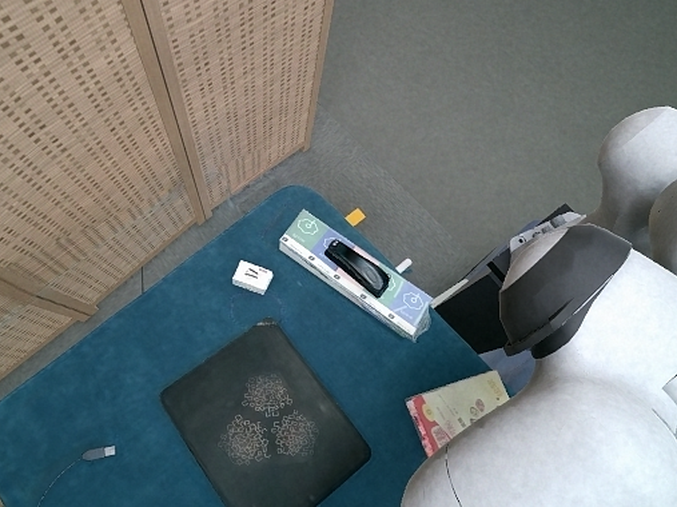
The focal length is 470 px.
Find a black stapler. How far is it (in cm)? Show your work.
Position in the image: (346, 259)
Edges: (328, 245), (386, 288)
Size in pixels = sqrt((386 - 328)^2 + (288 - 245)^2) = 72 px
True size ≈ 11.8 cm
Depth = focal length * true size / size in pixels = 470 * 11.8 / 72 = 77.0 cm
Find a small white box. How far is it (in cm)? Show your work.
Position in the image: (247, 272)
Edges: (236, 271), (269, 284)
Size in pixels = sqrt((269 - 236)^2 + (284 - 271)^2) = 35 px
True size ≈ 6.1 cm
Depth = focal length * true size / size in pixels = 470 * 6.1 / 35 = 81.9 cm
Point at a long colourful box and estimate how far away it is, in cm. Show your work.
Position in the image: (303, 240)
Edges: (288, 228), (429, 325)
Size in pixels = sqrt((429 - 288)^2 + (325 - 228)^2) = 171 px
True size ≈ 29.1 cm
Depth = focal length * true size / size in pixels = 470 * 29.1 / 171 = 80.0 cm
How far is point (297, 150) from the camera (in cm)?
174.7
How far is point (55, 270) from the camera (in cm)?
118.3
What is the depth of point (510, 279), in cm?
36.0
